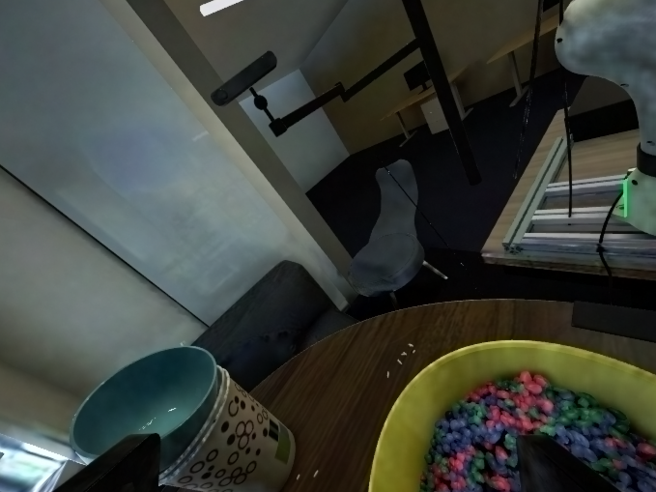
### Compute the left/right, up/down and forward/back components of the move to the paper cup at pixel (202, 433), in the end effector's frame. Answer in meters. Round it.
0.11 to the left / 0.07 down / 0.12 forward

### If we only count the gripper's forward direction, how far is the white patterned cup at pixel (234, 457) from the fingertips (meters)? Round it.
0.14

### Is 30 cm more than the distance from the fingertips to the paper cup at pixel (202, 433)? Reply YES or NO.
YES.

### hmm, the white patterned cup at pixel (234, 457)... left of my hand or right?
left

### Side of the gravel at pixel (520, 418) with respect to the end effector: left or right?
right

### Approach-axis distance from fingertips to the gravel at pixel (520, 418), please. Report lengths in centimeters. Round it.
9

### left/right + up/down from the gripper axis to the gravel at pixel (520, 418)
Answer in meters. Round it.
0.11 to the right / 0.04 down

